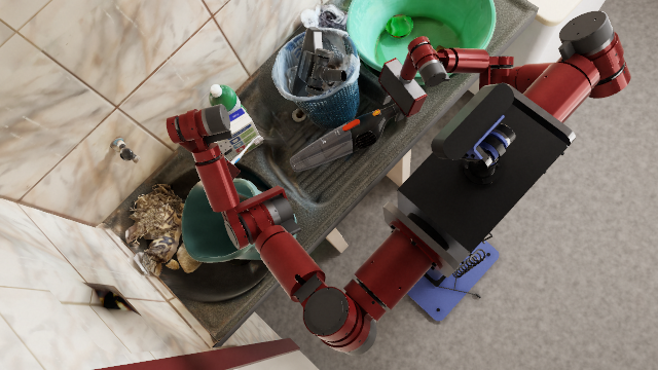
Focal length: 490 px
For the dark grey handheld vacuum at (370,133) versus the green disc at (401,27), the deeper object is the green disc.
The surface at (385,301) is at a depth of 97 cm.
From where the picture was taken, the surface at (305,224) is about 150 cm away.
